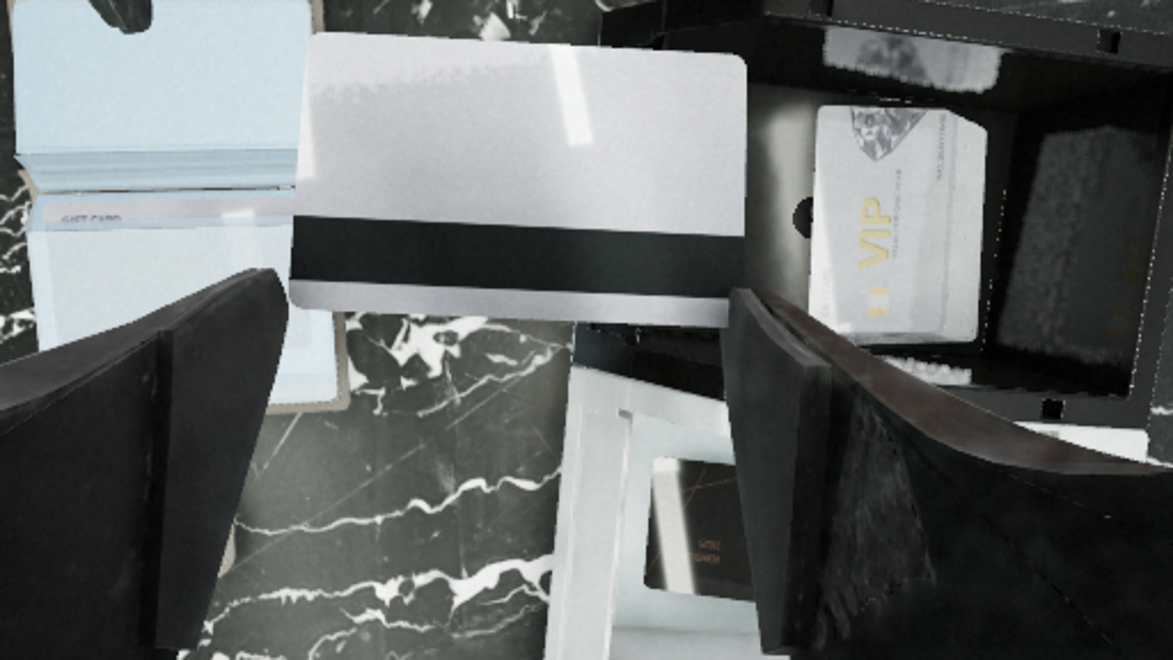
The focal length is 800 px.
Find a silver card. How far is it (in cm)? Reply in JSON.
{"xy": [862, 150], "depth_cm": 30.5}
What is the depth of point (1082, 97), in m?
0.282
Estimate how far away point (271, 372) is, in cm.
14.5
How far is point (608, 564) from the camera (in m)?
0.274
